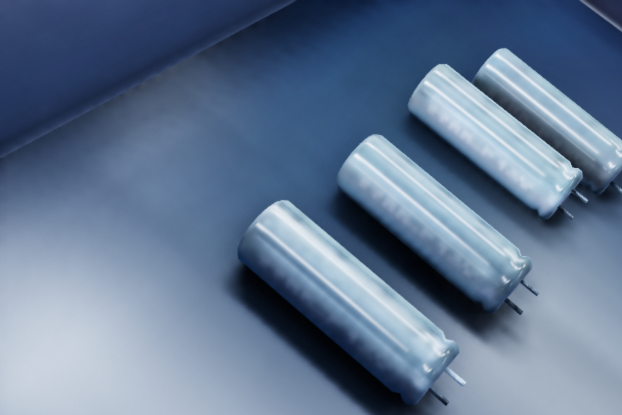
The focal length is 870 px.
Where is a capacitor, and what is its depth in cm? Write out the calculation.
Pixel: (459, 259)
Endpoints: (351, 153), (514, 290)
Size in pixels = sqrt((514 - 351)^2 + (290 - 153)^2) = 213 px
Physical size: about 4.0 cm
Distance from the camera = focal length * physical size / size in pixels = 870 * 4.0 / 213 = 16.3 cm
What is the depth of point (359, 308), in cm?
14.4
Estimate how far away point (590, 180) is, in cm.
20.5
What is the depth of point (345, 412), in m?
0.146
